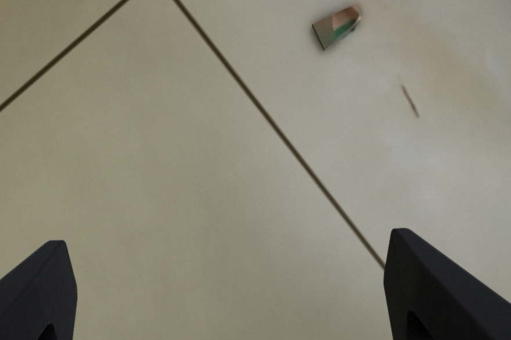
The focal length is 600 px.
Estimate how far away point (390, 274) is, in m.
0.110
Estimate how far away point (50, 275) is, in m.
0.098
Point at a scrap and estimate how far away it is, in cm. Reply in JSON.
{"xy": [337, 26], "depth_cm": 46.6}
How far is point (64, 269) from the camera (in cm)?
10.6
